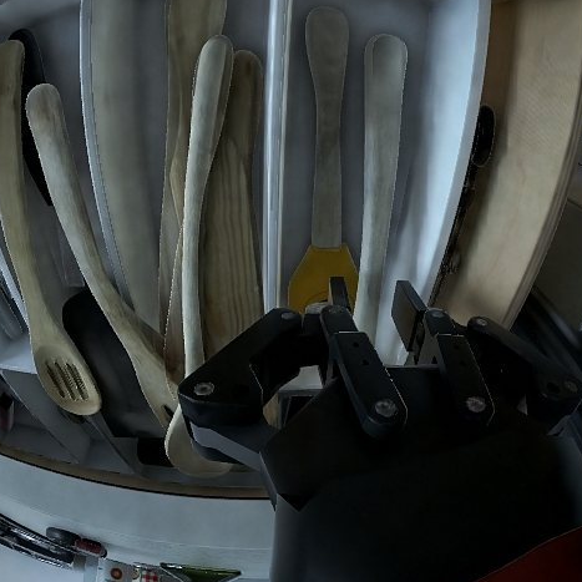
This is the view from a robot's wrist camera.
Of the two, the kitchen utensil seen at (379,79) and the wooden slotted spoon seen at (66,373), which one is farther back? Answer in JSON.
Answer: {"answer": "wooden slotted spoon"}
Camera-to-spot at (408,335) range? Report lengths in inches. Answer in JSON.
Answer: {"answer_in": 5.4}
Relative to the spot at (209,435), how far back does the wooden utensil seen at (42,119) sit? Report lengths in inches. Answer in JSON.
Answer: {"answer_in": 1.4}
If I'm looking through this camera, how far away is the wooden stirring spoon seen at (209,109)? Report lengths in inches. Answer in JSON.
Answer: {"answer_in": 4.9}
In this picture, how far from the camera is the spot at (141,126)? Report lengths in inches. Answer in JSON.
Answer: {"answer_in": 6.1}
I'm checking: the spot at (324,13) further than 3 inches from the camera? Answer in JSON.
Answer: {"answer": true}
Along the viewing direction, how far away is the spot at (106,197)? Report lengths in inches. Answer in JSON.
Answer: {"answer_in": 5.4}
